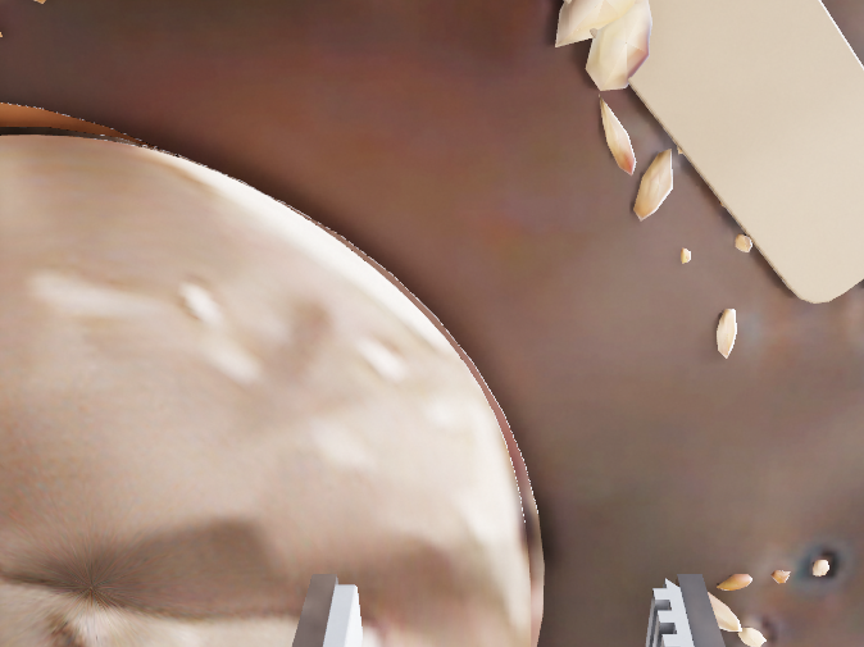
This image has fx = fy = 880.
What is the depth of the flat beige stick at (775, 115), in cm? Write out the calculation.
True size: about 2.7 cm
Edges: (698, 173), (857, 56)
Apparent size = sqrt((857 - 698)^2 + (173 - 56)^2) = 197 px
Depth = focal length * true size / apparent size = 880 * 2.7 / 197 = 12.1 cm
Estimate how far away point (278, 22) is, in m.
0.127
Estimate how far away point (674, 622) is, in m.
0.120
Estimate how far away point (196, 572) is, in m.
0.147
